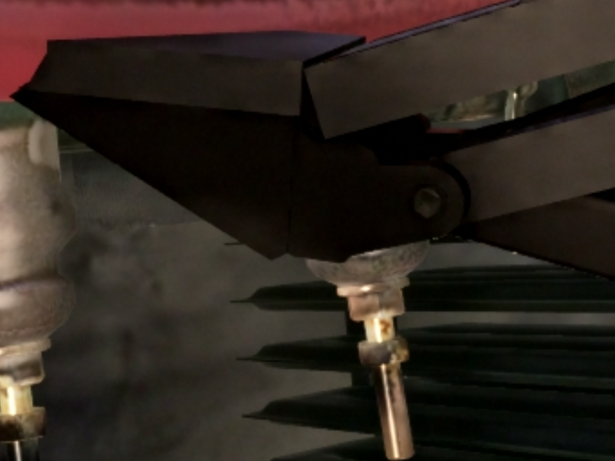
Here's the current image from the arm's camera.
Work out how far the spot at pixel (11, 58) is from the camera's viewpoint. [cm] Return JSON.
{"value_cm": 18.3}
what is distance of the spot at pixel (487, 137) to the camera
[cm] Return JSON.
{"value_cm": 18.2}
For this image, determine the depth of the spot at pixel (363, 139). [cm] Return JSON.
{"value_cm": 17.9}
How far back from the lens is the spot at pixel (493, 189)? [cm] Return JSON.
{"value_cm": 17.8}
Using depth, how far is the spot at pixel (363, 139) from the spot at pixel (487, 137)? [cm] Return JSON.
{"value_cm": 1.4}
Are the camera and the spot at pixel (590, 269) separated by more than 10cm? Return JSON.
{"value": true}
